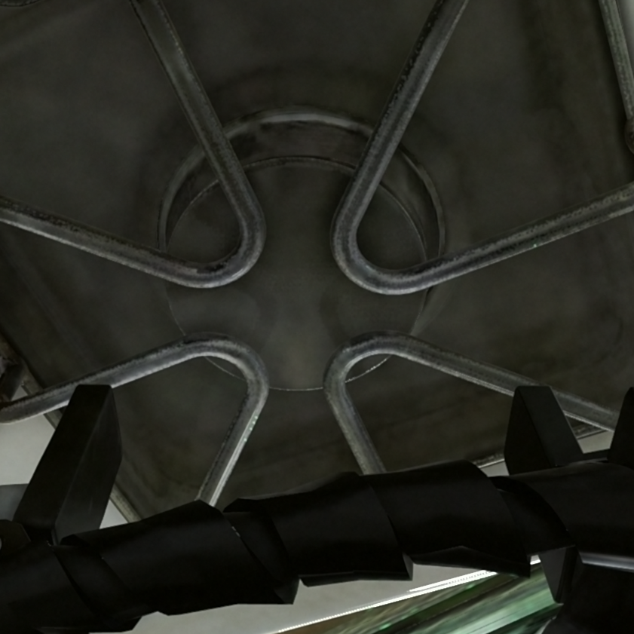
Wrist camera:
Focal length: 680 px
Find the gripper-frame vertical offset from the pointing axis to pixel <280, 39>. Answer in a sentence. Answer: The TCP, moving up or down in the tool frame to center on pixel <280, 39>, needs to go 62 millimeters up.
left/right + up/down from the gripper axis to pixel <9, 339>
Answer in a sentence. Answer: The sideways and vertical offset from the gripper's axis to pixel <9, 339> is 104 millimeters to the left and 34 millimeters down.
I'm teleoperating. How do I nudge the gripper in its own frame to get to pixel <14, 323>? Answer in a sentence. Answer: Using the gripper's own axes, the move from the fingertips to pixel <14, 323> is 103 millimeters to the left, 30 millimeters down and 69 millimeters forward.
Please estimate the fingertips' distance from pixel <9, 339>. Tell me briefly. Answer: Straight-line range from the fingertips to pixel <9, 339>: 127 millimeters.
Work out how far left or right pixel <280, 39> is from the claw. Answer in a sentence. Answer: Compared with the fingertips, pixel <280, 39> sits off to the side by 10 millimeters to the left.
